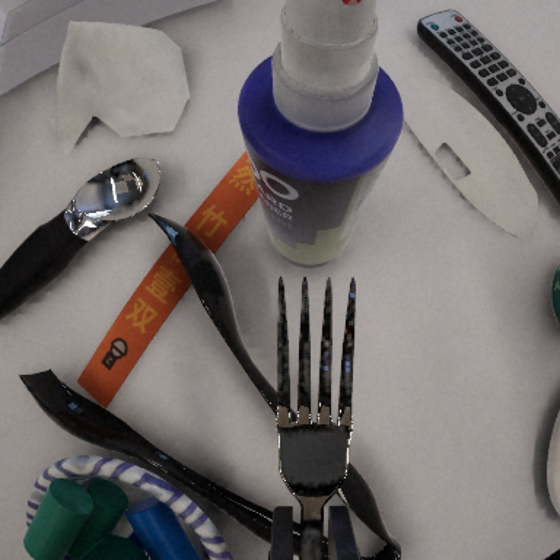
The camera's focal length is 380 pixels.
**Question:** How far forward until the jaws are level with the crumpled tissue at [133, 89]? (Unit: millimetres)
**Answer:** The axial distance from the jaws to the crumpled tissue at [133, 89] is 129 millimetres.

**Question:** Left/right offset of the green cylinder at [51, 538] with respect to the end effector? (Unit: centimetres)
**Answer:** The off-center distance of the green cylinder at [51, 538] from the gripper centerline is 14.9 centimetres left.

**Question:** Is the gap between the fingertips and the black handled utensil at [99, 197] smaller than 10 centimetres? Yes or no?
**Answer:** no

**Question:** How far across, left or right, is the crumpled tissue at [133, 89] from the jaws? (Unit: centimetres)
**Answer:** The side offset from the fingertips to the crumpled tissue at [133, 89] works out to 12.1 centimetres left.

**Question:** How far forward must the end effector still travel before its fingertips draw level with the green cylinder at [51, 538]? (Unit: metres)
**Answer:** In the pointing direction, the distance still to close between the jaws and the green cylinder at [51, 538] is 0.040 metres.

